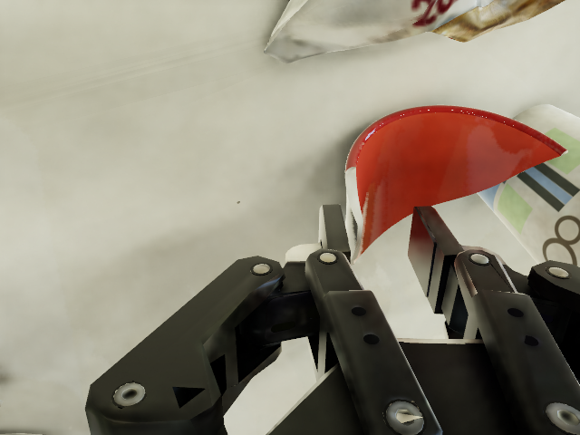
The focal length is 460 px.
In the real scene, the surface at x=450, y=148 and the surface at x=468, y=50 are separated by 3.9 centimetres, point to point.
In the real scene, the surface at x=565, y=121 and the surface at x=370, y=420 are separated by 19.4 centimetres, point to point.
In the real scene, the surface at x=538, y=389 and the surface at x=348, y=249 are separated by 6.5 centimetres, point to point.
From the lens, the surface at x=450, y=148 is about 19.5 centimetres away.
